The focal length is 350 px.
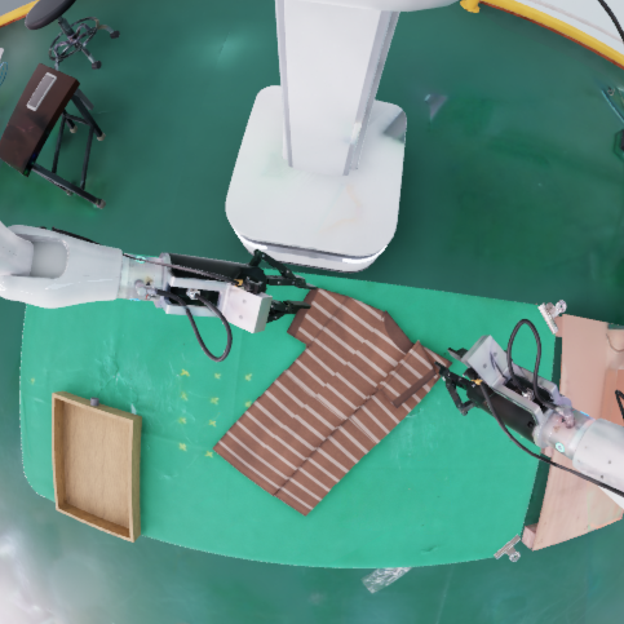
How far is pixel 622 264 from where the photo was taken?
1.343 metres

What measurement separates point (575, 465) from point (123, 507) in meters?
0.799

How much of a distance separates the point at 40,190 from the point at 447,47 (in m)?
2.280

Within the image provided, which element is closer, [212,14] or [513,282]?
[513,282]

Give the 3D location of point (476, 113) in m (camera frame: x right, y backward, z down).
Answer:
(0.792, -1.388, -0.975)

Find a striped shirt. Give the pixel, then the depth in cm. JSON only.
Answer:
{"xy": [315, 394], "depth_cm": 62.0}

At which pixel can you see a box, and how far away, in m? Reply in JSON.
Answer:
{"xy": [80, 455], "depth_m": 0.603}

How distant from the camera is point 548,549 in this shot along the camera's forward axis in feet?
4.027

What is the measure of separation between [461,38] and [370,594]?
2.923 metres

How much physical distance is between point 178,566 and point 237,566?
27.9 centimetres

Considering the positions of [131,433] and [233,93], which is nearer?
[131,433]

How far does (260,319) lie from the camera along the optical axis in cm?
40.9

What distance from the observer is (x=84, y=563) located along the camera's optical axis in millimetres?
1201

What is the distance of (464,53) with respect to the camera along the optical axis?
4.662 feet

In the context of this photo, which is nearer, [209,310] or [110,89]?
[209,310]

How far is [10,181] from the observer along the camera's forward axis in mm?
1340

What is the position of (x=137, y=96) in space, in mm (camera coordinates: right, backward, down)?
(-900, -1376, -1061)

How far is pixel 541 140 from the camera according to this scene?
1.386m

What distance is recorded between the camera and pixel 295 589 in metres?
1.216
